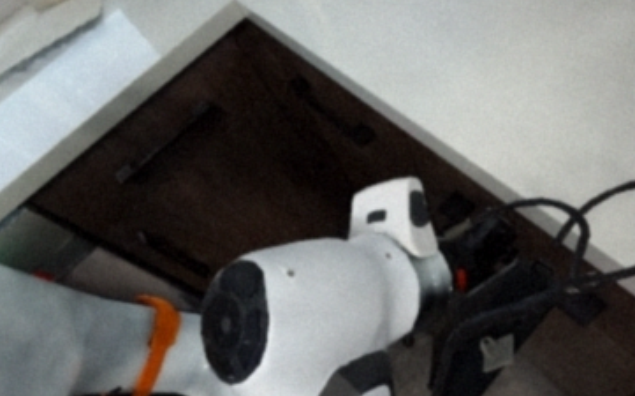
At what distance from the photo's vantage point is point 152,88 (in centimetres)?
79.4

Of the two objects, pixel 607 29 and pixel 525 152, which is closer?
pixel 525 152

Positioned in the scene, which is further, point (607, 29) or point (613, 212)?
point (607, 29)

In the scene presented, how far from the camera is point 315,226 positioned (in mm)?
1294

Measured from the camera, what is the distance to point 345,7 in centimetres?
65.1

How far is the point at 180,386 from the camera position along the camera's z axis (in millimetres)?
323

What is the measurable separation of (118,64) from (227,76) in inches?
7.31

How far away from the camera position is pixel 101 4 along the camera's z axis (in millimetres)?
967

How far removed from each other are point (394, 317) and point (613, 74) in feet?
1.152

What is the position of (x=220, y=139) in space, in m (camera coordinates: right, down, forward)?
(-0.197, -0.117, 0.943)

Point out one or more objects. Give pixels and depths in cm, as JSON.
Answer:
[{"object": "white paper sheet", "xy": [53, 20], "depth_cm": 101.6}, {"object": "cabinet door", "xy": [231, 194], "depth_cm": 104.3}]

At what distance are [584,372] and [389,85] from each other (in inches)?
21.93

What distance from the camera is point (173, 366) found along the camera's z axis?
31.1cm

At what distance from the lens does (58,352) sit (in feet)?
0.568

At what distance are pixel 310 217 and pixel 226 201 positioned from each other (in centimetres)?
29.2

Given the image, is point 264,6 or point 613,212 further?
point 264,6

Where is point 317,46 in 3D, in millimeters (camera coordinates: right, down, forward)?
(5, -210, 630)

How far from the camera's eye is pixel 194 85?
0.846 meters
